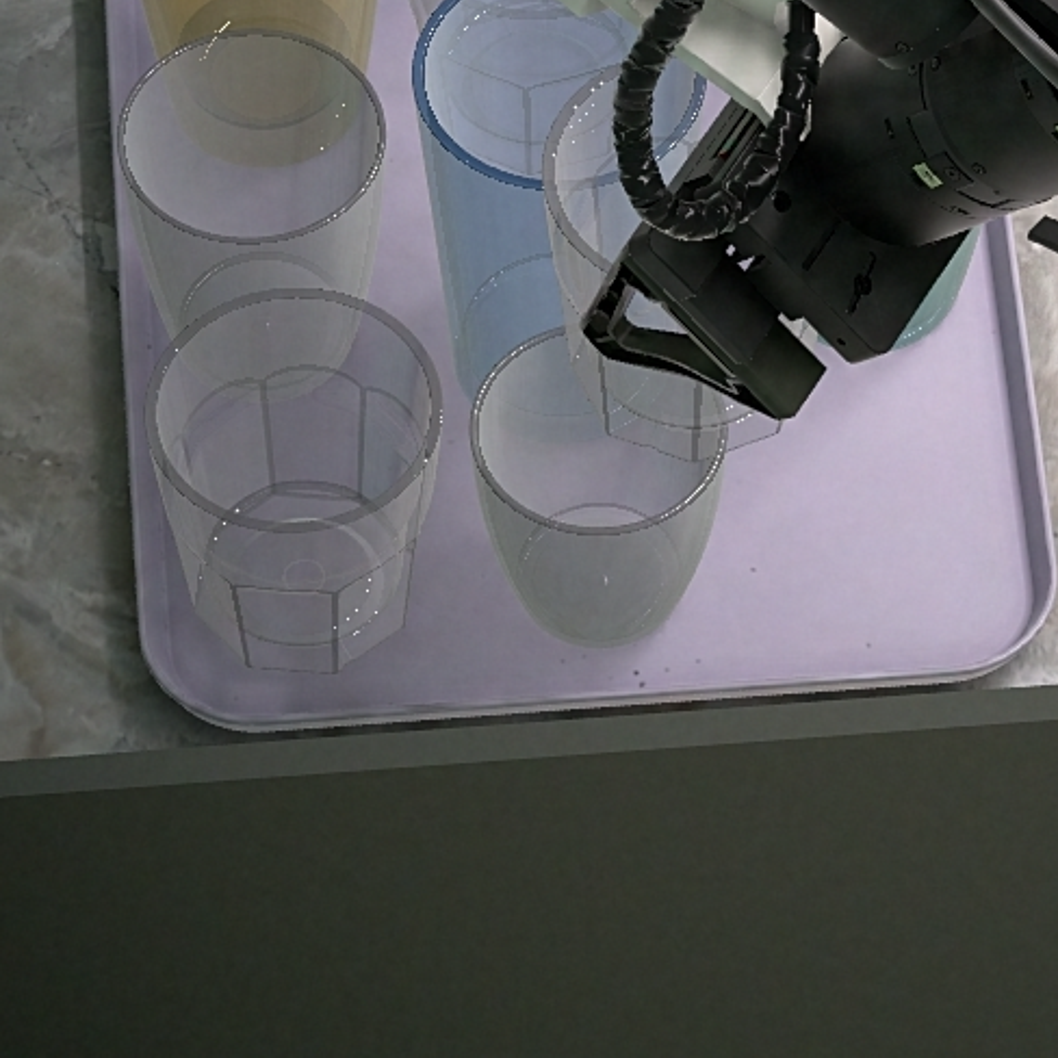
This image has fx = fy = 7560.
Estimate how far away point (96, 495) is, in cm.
221.8
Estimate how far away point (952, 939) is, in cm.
113.6
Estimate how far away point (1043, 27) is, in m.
1.861
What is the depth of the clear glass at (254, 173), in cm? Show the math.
True size ≈ 7.5 cm
Endpoints: (126, 200), (385, 147)
Size in the image = sqrt((385 - 126)^2 + (200 - 147)^2) = 264 px
Depth = focal length * true size / size in the image = 7560 * 7.5 / 264 = 214.8 cm
